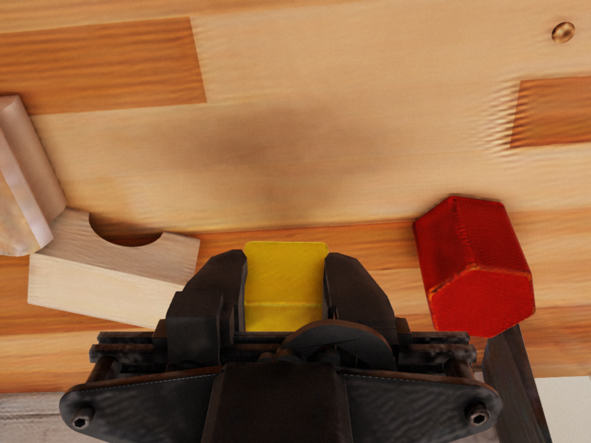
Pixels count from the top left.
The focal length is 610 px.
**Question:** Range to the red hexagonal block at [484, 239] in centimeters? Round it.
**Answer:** About 22 cm from the camera.

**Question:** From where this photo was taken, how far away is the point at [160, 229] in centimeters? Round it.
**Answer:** The depth is 26 cm.

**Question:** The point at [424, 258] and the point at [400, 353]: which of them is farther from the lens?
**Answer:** The more distant is the point at [424, 258].

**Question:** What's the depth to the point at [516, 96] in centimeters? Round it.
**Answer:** It's roughly 21 cm from the lens.

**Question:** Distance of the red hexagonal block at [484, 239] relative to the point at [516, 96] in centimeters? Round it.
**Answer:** Somewhere around 5 cm.

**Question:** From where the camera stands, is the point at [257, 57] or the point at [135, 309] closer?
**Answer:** The point at [257, 57] is in front.

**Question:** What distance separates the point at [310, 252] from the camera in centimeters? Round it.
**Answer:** It's 20 cm away.

